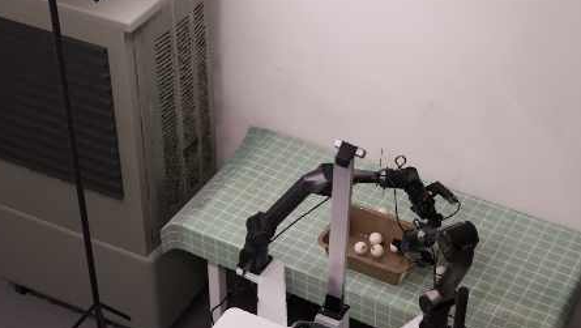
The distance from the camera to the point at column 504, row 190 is 363 cm.
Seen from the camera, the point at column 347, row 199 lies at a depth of 297 cm.
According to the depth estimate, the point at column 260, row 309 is 333 cm from the camera.
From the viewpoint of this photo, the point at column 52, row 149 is 371 cm away.
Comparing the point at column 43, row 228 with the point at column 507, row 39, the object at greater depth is the point at column 43, row 228.
